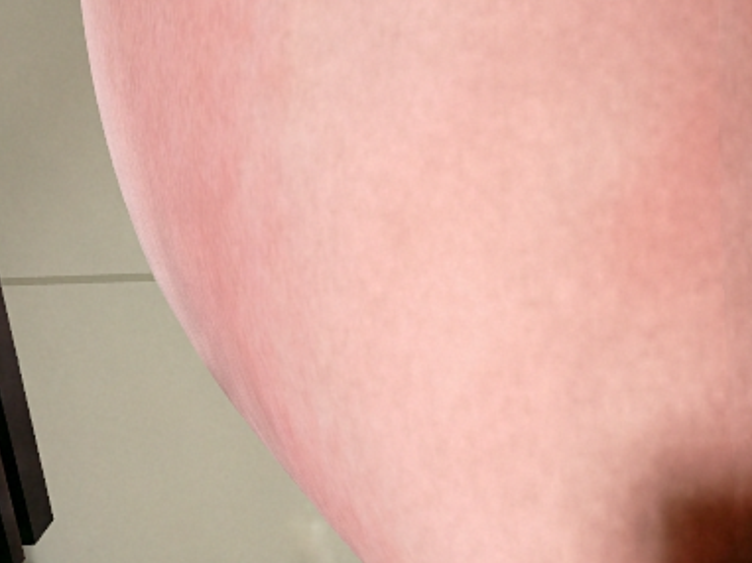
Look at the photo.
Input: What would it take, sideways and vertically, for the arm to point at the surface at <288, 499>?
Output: 8.4 cm to the left / 20.0 cm down.
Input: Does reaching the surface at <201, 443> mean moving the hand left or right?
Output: Left.
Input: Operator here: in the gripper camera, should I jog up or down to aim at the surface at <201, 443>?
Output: Down.
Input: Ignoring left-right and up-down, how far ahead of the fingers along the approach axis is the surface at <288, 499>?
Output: 31.3 cm.
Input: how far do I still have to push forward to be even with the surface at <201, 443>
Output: 33.0 cm.
